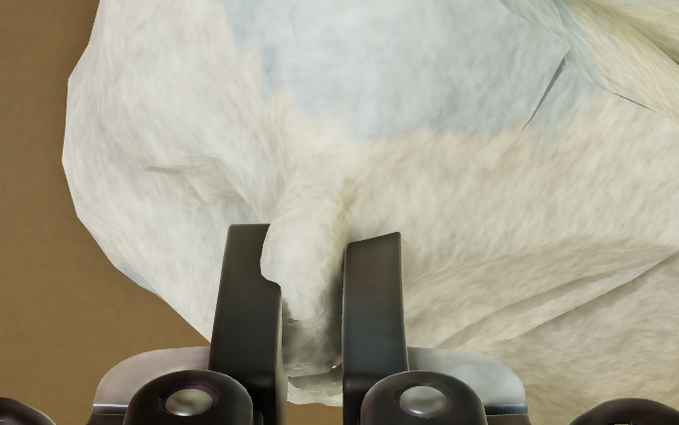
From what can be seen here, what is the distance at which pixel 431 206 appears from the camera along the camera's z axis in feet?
0.541

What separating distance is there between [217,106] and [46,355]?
13.1 centimetres

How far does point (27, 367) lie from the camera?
289mm

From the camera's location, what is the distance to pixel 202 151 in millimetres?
180

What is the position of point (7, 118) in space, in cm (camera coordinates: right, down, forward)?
(-6.6, -1.9, 26.3)

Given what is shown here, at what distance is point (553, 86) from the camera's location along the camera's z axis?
167 mm

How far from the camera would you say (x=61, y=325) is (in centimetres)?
28.6

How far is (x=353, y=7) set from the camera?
162 mm

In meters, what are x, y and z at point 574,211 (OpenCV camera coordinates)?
(0.032, 0.000, 0.178)

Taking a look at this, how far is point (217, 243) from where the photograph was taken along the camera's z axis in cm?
18.9

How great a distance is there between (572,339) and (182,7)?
83 millimetres

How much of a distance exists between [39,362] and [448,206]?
0.494 feet

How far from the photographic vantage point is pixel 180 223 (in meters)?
0.194

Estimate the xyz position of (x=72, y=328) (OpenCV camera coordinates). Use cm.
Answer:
(-5.8, 2.5, 28.7)

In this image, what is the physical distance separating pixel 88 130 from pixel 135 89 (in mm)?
23

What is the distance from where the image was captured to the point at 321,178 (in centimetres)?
15.7

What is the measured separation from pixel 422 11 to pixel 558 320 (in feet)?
0.227

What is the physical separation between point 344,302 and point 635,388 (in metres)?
0.096
